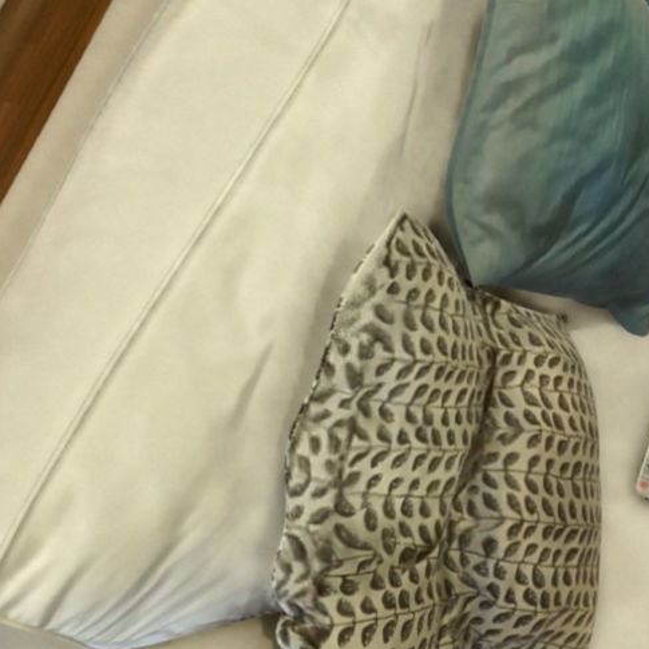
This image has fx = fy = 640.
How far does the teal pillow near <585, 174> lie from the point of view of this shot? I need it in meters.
0.657 m
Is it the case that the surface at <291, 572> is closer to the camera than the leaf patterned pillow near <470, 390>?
yep
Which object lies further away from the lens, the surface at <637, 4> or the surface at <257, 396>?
the surface at <637, 4>
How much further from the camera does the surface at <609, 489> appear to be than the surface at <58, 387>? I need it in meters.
0.317 m
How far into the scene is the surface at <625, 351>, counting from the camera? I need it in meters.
0.778 m
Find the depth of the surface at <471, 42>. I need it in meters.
0.763 m
